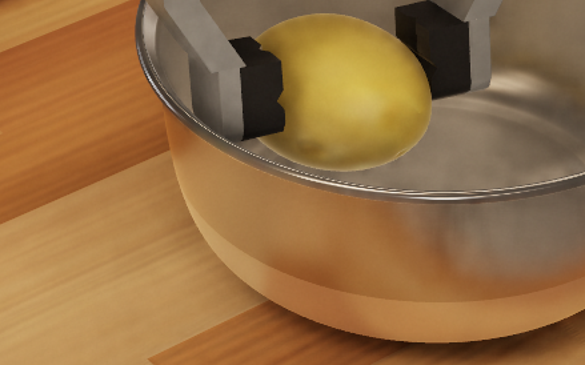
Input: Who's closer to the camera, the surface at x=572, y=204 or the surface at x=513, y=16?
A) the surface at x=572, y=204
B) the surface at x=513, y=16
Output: A
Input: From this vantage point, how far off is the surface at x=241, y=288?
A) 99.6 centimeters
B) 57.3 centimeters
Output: B
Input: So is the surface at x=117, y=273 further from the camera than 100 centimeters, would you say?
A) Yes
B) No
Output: B
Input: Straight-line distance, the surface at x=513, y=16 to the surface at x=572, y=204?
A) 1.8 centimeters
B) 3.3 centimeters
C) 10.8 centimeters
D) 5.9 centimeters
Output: C
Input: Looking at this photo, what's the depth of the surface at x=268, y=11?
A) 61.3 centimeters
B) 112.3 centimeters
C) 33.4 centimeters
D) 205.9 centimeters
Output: A
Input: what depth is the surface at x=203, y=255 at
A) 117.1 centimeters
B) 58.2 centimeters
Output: B
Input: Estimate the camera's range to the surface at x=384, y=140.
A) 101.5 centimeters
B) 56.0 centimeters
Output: B
